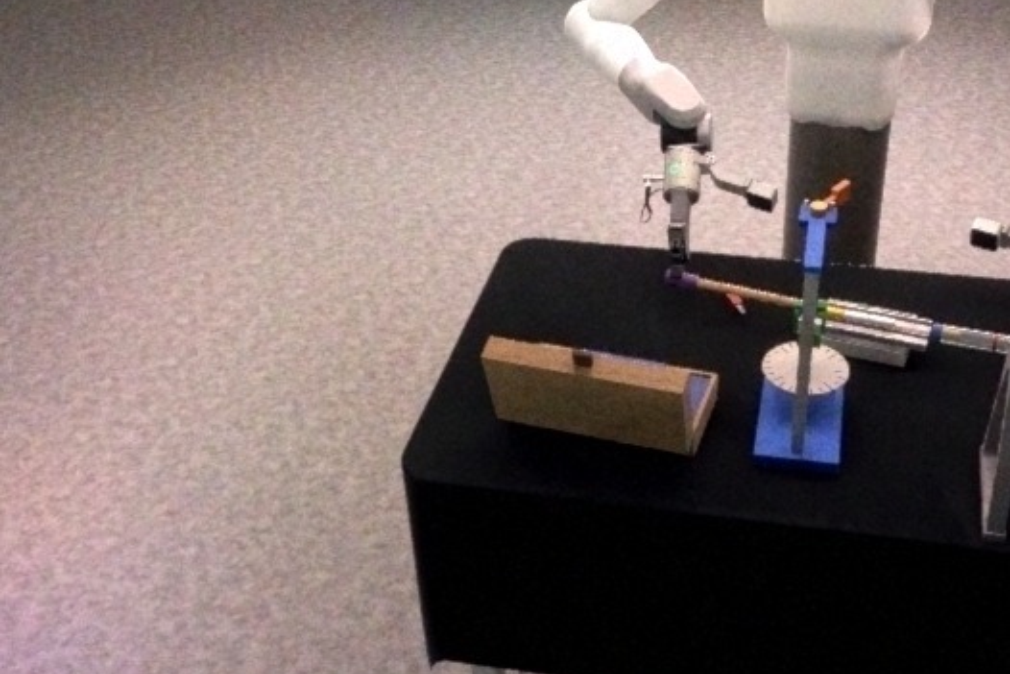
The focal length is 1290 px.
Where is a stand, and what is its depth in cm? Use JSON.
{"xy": [799, 433], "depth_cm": 160.9}
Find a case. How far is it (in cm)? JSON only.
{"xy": [536, 396], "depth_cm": 161.4}
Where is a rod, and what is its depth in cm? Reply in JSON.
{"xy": [688, 281], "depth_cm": 188.7}
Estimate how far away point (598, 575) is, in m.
1.668
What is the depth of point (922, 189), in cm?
371.1
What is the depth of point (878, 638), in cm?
163.7
